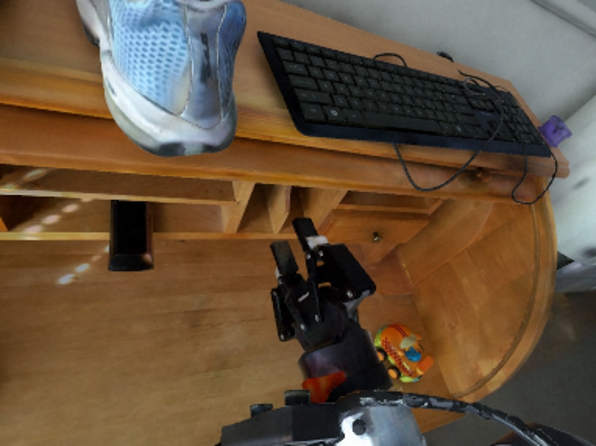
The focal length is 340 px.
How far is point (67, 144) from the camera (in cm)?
27.0
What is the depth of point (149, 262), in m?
0.448
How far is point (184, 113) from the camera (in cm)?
21.4
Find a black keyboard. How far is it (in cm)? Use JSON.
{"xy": [306, 83], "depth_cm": 33.5}
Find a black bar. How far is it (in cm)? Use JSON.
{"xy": [131, 233], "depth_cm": 44.6}
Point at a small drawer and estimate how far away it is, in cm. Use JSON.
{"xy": [356, 228], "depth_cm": 58.5}
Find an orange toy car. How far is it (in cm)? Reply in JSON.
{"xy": [414, 356], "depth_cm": 69.1}
